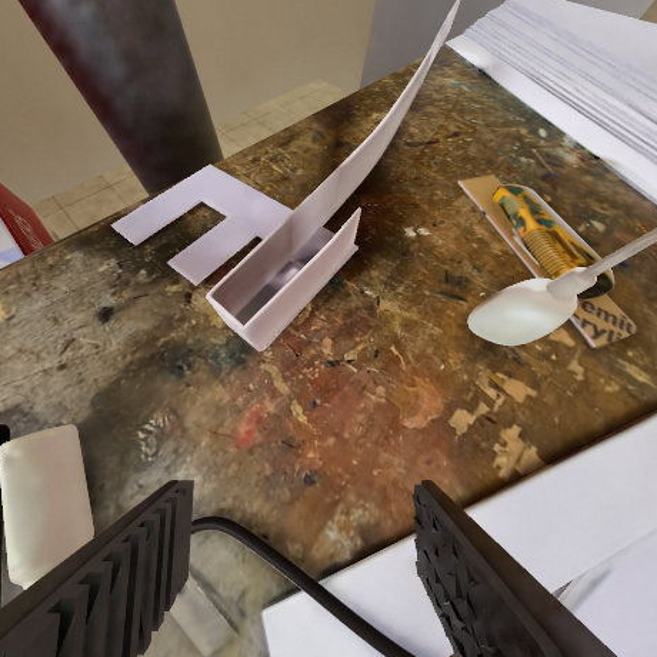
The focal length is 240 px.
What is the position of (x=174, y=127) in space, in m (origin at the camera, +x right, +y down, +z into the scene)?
(-0.224, -0.288, 0.323)

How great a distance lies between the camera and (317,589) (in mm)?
125

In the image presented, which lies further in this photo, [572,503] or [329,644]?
[572,503]

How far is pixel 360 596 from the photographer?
13.0 centimetres

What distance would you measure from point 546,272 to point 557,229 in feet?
0.139

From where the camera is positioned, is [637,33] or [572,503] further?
[637,33]

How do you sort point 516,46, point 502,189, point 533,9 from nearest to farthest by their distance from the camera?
point 502,189, point 516,46, point 533,9

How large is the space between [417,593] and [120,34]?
21.50 inches

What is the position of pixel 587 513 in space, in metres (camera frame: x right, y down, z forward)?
(0.155, 0.112, 0.155)

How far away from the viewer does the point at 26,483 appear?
0.360 feet

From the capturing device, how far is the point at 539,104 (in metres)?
0.371

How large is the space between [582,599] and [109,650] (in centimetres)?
22.3

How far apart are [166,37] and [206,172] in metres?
0.166

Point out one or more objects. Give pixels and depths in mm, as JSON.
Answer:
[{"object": "white sheet", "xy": [584, 50], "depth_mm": 420}, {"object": "brown cardboard strip", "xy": [606, 330], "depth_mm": 215}]

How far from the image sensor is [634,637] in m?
0.135

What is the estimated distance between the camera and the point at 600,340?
0.211 m

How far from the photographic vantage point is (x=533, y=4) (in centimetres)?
49.3

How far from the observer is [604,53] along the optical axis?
1.349ft
